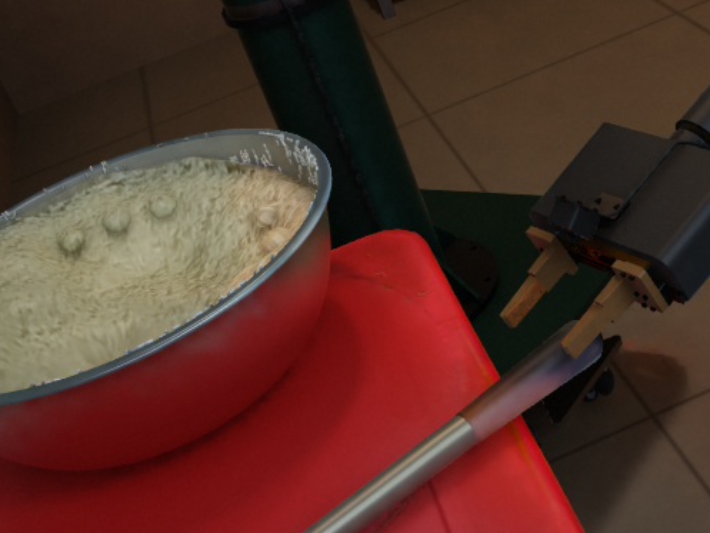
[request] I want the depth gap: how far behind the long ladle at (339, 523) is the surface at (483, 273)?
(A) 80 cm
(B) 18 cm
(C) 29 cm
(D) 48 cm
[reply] A
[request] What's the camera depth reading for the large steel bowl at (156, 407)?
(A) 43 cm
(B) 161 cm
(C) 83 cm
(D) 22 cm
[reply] C
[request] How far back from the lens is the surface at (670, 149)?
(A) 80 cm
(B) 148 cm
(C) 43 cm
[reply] A
